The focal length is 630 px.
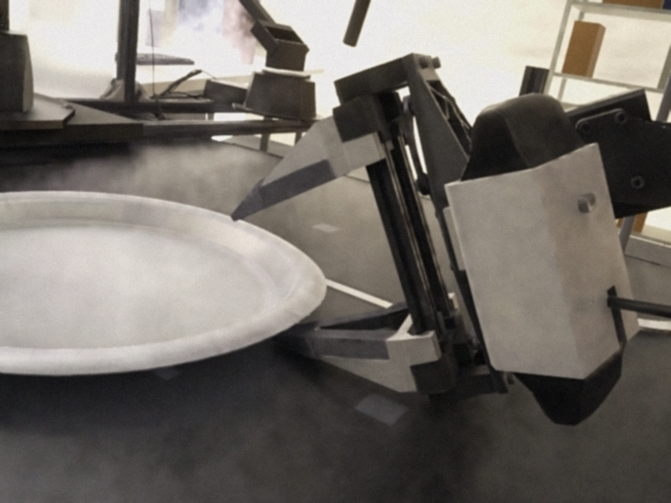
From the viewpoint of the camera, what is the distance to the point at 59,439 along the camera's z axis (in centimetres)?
22.5

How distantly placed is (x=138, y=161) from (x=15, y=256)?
0.31 meters

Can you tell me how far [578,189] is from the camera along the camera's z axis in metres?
0.16

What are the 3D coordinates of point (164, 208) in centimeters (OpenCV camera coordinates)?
(-12.6, -3.2, 46.1)

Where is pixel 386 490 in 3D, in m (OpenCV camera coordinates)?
(0.019, 0.087, 0.227)

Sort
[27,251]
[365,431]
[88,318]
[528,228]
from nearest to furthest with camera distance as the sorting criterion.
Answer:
[528,228] < [365,431] < [88,318] < [27,251]

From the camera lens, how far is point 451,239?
0.24 meters

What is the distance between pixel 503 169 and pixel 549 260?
0.085 ft

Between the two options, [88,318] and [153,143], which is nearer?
[88,318]

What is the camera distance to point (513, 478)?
0.805ft

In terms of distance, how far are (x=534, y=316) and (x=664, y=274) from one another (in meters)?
0.47

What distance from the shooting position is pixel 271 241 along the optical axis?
16.79 inches

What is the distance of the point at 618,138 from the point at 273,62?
885mm

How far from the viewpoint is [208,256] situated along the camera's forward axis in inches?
16.65

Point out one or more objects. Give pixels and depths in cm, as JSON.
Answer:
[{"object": "white plate", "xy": [94, 260], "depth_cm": 38.4}]

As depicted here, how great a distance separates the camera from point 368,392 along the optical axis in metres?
0.29

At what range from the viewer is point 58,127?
60.2 cm

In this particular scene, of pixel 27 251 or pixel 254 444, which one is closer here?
pixel 254 444
